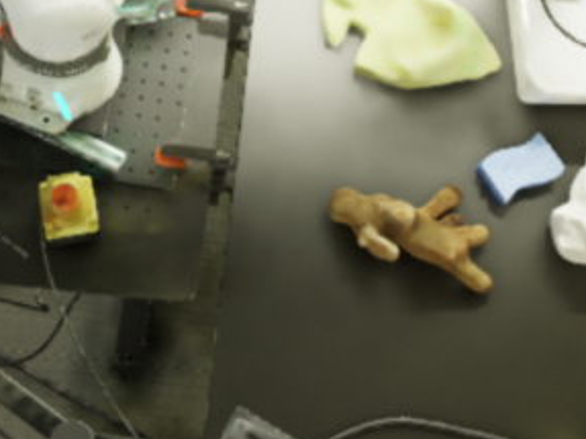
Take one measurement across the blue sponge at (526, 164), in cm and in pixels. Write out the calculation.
True size ~ 11.4 cm
Endpoints: (485, 185), (553, 151)
Size in the image = sqrt((553 - 485)**2 + (185 - 151)**2) = 76 px
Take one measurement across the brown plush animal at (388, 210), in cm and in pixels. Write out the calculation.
True size ~ 20.7 cm
Endpoints: (335, 192), (481, 243)
Size in the image = sqrt((481 - 335)**2 + (243 - 192)**2) = 155 px
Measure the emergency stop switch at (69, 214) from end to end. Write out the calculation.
True size ~ 8.9 cm
Endpoints: (63, 175), (74, 242)
Size in the image = sqrt((74 - 63)**2 + (242 - 175)**2) = 68 px
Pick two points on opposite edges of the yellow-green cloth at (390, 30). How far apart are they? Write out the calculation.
True size ~ 27.9 cm
Endpoints: (322, 11), (499, 62)
Size in the image = sqrt((499 - 322)**2 + (62 - 11)**2) = 184 px
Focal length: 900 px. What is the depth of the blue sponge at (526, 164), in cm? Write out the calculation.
Depth = focal length * true size / size in the image = 900 * 11.4 / 76 = 135.0 cm
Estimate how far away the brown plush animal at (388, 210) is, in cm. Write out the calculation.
Depth = focal length * true size / size in the image = 900 * 20.7 / 155 = 120.2 cm
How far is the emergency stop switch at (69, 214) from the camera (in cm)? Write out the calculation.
Depth = focal length * true size / size in the image = 900 * 8.9 / 68 = 117.8 cm
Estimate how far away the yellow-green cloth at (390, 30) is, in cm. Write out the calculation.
Depth = focal length * true size / size in the image = 900 * 27.9 / 184 = 136.5 cm
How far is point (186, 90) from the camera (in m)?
1.225
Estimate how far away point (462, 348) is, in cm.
121.4
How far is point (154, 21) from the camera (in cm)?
124.4
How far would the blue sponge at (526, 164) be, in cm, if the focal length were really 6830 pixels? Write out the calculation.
Depth = focal length * true size / size in the image = 6830 * 11.4 / 76 = 1024.5 cm
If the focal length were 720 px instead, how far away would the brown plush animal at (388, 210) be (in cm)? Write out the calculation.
Depth = focal length * true size / size in the image = 720 * 20.7 / 155 = 96.2 cm
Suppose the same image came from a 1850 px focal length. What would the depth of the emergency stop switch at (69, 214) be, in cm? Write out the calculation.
Depth = focal length * true size / size in the image = 1850 * 8.9 / 68 = 242.1 cm
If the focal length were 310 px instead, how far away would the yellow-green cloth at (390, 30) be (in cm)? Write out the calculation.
Depth = focal length * true size / size in the image = 310 * 27.9 / 184 = 47.0 cm
